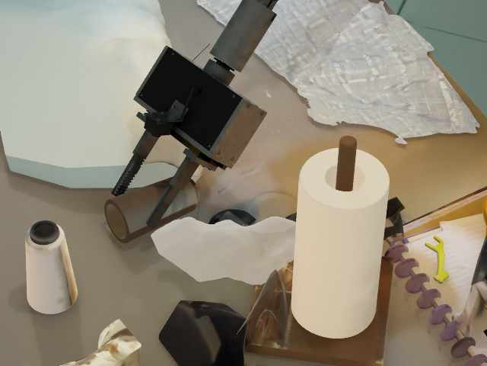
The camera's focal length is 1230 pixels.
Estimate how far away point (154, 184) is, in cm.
148.2
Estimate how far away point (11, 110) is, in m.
1.574
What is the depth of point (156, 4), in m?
1.749
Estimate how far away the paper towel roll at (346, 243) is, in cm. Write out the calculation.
Real span ≈ 9.2 cm
Endpoints: (295, 240), (382, 246)
Span in pixels = √((382 - 295)² + (246 - 240)²) = 87 px
Distance = focal length × real span / span in pixels = 1230 × 9.2 / 87 = 130.1 cm
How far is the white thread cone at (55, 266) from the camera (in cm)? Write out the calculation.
Real span ≈ 5.1 cm
Endpoints: (25, 267), (72, 266)
Span in pixels = √((72 - 25)² + (267 - 266)²) = 47 px
Distance = focal length × real span / span in pixels = 1230 × 5.1 / 47 = 133.5 cm
